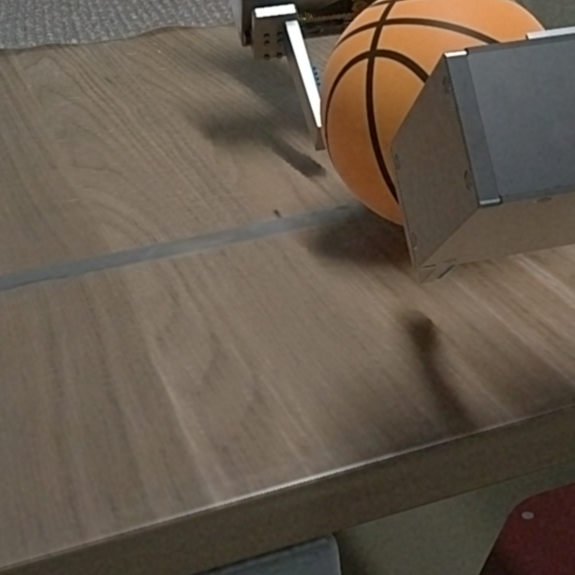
Q: Am I right that pixel (x=476, y=195) is closer to the camera than the bubble wrap sheet at pixel (x=119, y=13), or not? Write 1 for yes and 0 for no.
A: 1
Q: Which has more distance from the camera: pixel (x=371, y=102) or pixel (x=328, y=216)?
A: Pixel (x=328, y=216).
Q: Distance of pixel (x=215, y=187) from the lens? Roughly is fine.
A: 65 centimetres.
Q: Distance between pixel (x=119, y=182) and the bubble wrap sheet at pixel (x=119, y=13) please
Roughly is fine.
A: 51 centimetres.
Q: How far does pixel (x=119, y=182) lie from the point of view of this shot? Roughly is fine.
A: 68 centimetres.
Q: Tell me the distance from the viewpoint to pixel (x=185, y=275). Roughly is fine.
A: 54 centimetres.
Q: How far into the scene is pixel (x=353, y=245), counting from the camera? Roughly is fine.
A: 55 centimetres.
Q: In the actual world, pixel (x=215, y=187) is how far from pixel (x=328, y=216)? Roughly is fine.
A: 9 centimetres.
